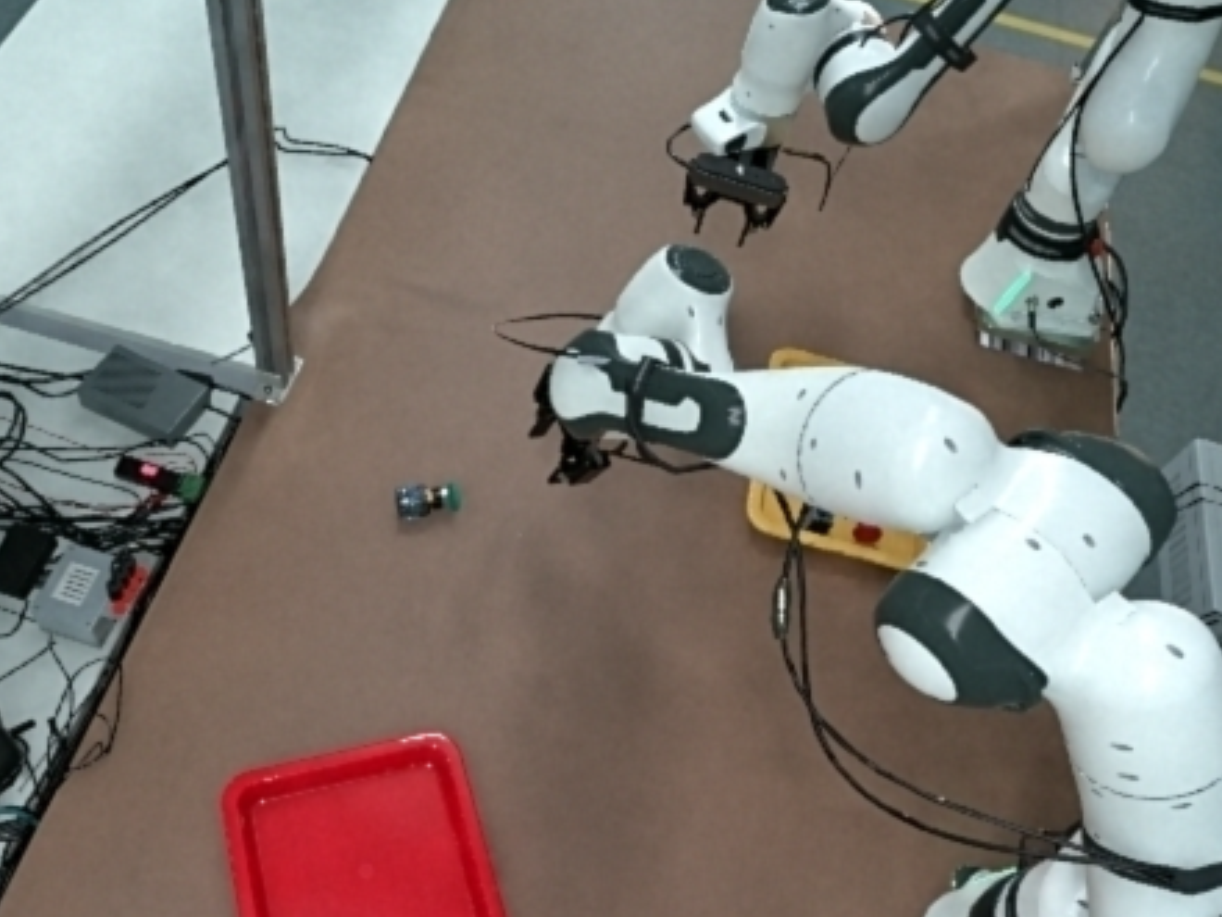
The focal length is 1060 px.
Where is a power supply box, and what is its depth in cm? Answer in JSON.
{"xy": [65, 612], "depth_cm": 118.8}
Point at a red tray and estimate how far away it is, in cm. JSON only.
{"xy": [345, 910], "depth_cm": 111.4}
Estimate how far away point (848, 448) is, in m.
0.737
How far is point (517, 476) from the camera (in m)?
1.410
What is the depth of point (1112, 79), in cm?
130.1
